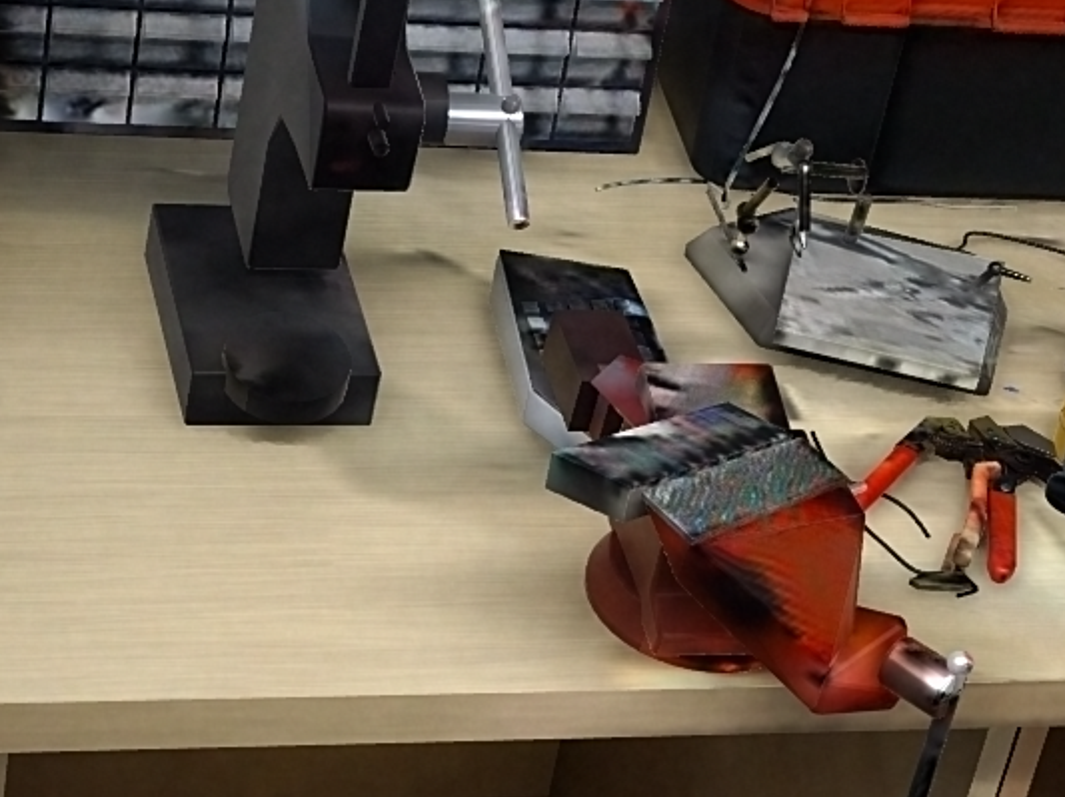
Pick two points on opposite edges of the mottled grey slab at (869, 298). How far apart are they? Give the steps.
True size ≈ 14.2 cm
Endpoints: (787, 280), (990, 326)
Size in the image = √((990 - 787)² + (326 - 280)²) = 208 px
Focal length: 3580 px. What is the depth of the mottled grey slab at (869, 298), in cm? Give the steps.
Distance from the camera = focal length × true size / size in the image = 3580 × 14.2 / 208 = 244.4 cm
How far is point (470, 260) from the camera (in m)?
2.45
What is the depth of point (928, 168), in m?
2.60
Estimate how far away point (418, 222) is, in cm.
247.4
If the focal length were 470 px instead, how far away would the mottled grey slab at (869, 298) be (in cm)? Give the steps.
Distance from the camera = focal length × true size / size in the image = 470 × 14.2 / 208 = 32.1 cm
